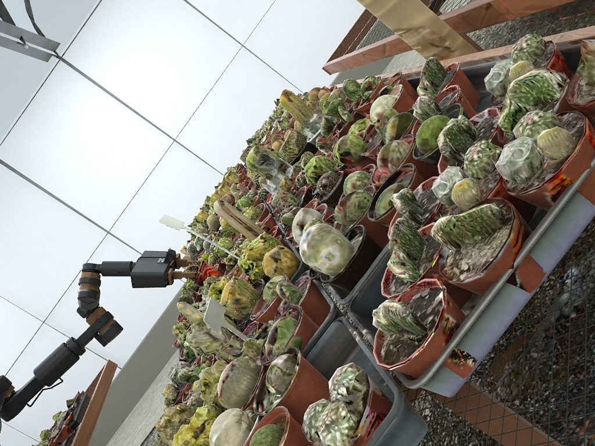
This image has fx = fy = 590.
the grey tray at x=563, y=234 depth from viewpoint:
547 millimeters.
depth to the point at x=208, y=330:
1058 millimeters.
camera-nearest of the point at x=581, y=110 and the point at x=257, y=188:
The point at x=581, y=110.
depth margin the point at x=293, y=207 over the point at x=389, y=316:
680 millimeters.
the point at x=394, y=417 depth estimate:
544 millimeters.
